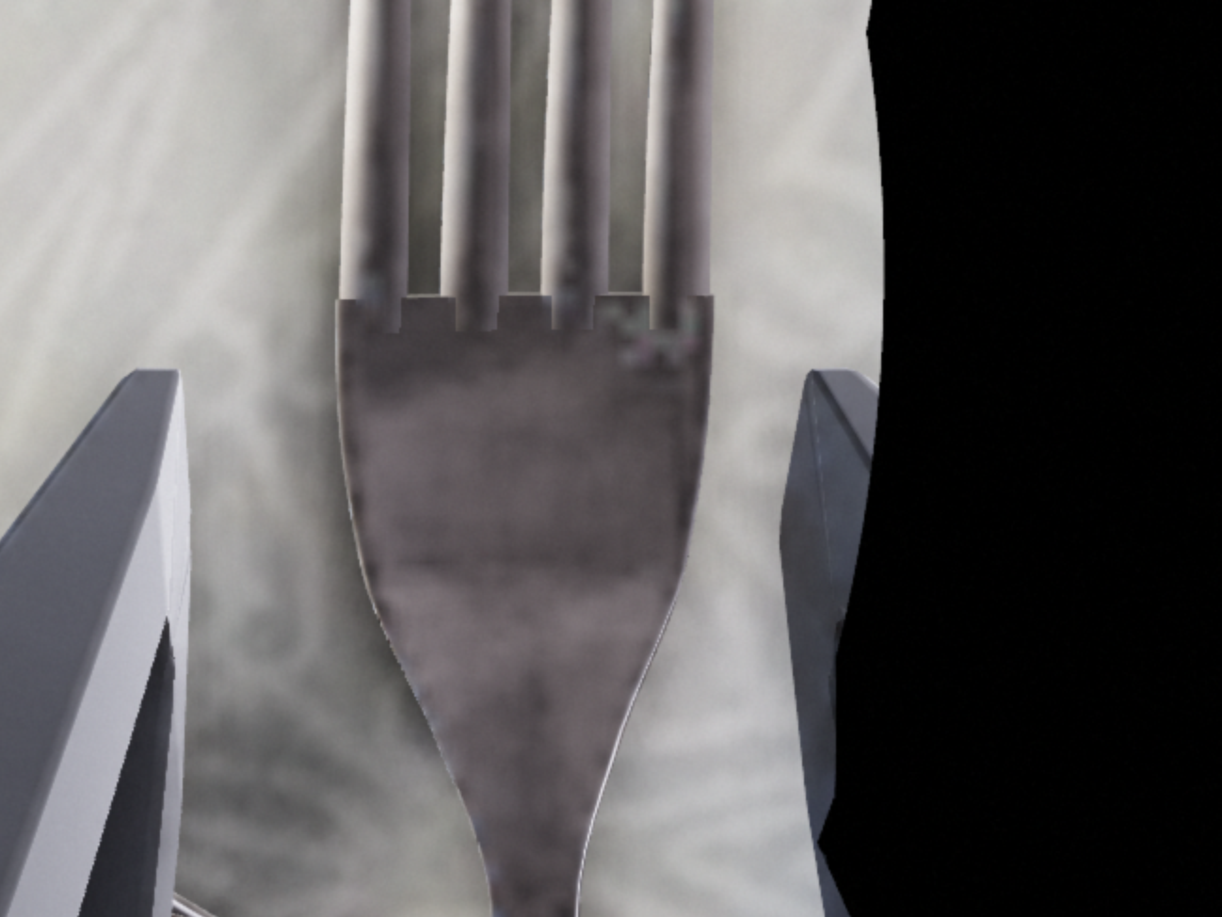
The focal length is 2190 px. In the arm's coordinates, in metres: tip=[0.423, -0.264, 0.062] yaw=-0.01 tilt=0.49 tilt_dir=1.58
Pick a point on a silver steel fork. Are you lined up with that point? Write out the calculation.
Silver steel fork: at (590, 490)
Going straight down, the gripper lands at: (480, 406)
Error right in the picture: about 0.007 m
Error up in the picture: about -0.006 m
Picture right, in the arm's axes = (cos(yaw), sin(yaw)) = (cos(-0.01), sin(-0.01)) = (1.000, -0.010)
Picture up, in the arm's axes = (-sin(yaw), cos(yaw)) = (0.010, 1.000)
Move = error right * picture right + error up * picture up = 0.007 * (1.000, -0.010) + (-0.006) * (0.010, 1.000) = (0.007, -0.006) m
Target = tip + move = (0.423, -0.264) + (0.007, -0.006) = (0.430, -0.270) m
Length of the move = sqrt(0.007^2 + (-0.006)^2) = 0.009 m
Lined up (within 0.02 m)? 0.009 < 0.02, so yes
